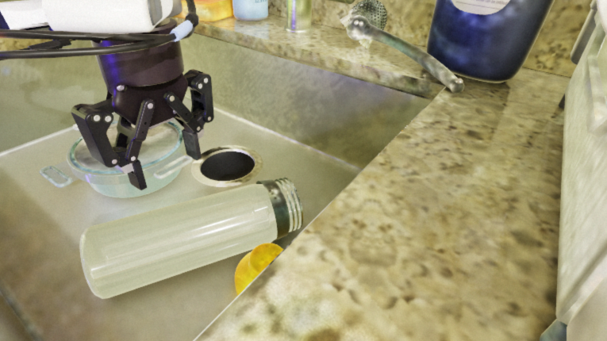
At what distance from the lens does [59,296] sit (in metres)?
0.31

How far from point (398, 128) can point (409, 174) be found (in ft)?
0.65

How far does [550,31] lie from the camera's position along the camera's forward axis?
0.38 meters

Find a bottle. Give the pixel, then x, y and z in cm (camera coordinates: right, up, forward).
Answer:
[113, 256], at (-16.3, -7.4, 28.1)

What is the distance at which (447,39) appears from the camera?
1.214 ft

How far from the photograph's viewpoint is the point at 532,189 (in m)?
0.22

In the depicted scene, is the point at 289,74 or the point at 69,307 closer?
the point at 69,307

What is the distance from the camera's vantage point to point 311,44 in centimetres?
46.6

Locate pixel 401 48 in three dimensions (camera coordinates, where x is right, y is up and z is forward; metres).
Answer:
(0.117, 0.145, 0.389)

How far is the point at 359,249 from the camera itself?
0.17 meters

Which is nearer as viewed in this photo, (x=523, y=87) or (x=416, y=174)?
(x=416, y=174)

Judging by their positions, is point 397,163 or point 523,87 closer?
point 397,163

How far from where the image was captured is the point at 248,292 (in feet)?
0.50

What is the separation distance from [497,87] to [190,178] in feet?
1.31

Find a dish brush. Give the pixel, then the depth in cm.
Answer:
(370, 23), 42.0 cm

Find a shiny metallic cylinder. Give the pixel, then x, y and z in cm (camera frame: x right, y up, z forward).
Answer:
(304, 10), at (0.1, 23.9, 48.9)

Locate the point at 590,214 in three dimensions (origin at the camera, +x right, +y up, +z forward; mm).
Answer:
(116, -18, 132)

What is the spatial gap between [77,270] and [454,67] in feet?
1.52

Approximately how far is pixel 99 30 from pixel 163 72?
7.9 cm

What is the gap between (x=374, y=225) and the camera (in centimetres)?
18.9
